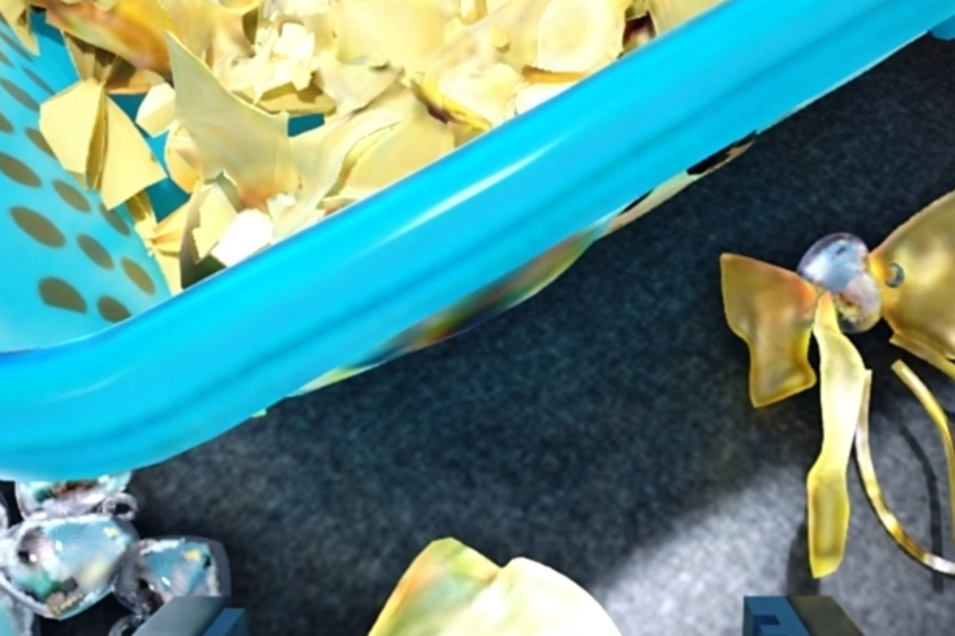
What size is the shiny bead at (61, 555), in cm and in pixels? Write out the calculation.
Physical span: about 1.5 cm
Edges: (12, 526), (113, 585)
Apparent span = sqrt((113 - 12)^2 + (585 - 526)^2) = 117 px
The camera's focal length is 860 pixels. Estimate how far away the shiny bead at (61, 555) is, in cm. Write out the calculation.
Distance = focal length * physical span / apparent span = 860 * 1.5 / 117 = 11.0 cm
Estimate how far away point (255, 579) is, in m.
0.13
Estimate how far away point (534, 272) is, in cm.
11.8
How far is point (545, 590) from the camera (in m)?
0.09
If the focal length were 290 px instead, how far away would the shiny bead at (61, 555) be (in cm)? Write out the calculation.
Distance = focal length * physical span / apparent span = 290 * 1.5 / 117 = 3.7 cm
